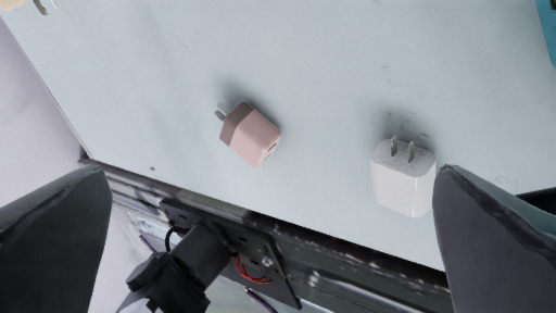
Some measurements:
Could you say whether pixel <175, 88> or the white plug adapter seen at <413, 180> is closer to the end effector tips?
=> the white plug adapter seen at <413, 180>
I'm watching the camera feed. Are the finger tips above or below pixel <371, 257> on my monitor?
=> above
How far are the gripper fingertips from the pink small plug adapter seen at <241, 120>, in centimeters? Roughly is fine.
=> 34 cm
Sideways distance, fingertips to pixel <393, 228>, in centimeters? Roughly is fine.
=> right: 10 cm
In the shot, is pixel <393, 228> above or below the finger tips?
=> below
